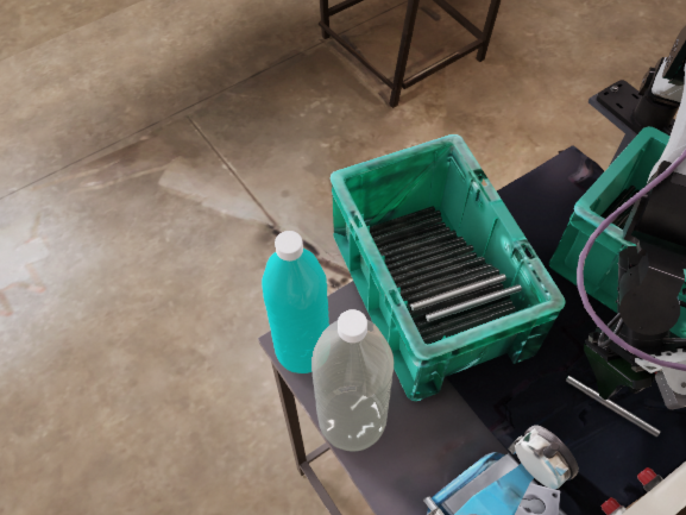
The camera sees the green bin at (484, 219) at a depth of one hundred centimetres.
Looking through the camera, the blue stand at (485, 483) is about eighty-six centimetres away.
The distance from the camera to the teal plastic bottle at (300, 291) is eighty-one centimetres.
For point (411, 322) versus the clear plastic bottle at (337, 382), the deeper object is point (411, 322).
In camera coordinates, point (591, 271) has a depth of one hundred five centimetres.
